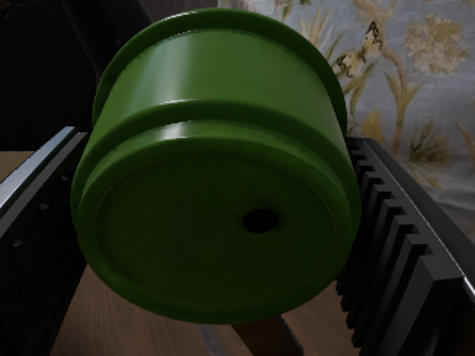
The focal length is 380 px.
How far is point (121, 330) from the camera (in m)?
0.388
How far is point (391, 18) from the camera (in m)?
0.434
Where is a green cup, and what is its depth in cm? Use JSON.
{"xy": [240, 147], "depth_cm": 3.9}
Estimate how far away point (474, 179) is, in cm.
33.0
